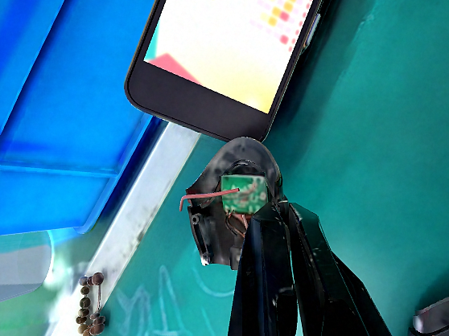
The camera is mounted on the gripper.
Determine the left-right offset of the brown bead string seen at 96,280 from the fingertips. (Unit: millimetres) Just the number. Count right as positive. -145
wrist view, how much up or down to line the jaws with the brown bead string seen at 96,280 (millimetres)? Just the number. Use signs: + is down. +115
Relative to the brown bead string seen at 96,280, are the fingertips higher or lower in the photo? higher
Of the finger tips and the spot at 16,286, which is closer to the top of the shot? the finger tips
